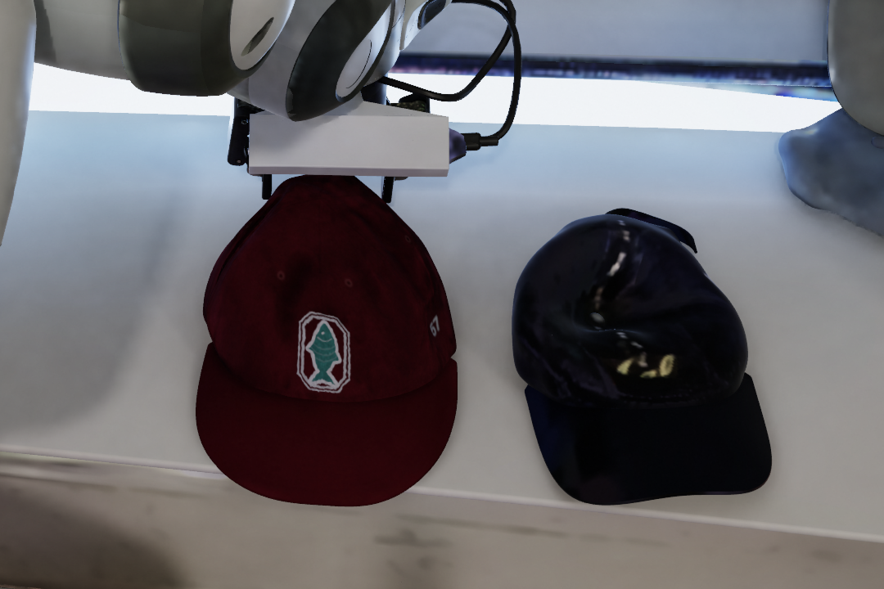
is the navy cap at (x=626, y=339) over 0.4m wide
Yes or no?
No

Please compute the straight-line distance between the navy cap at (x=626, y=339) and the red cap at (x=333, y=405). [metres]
About 0.21m

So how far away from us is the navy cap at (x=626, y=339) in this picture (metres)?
About 1.28m

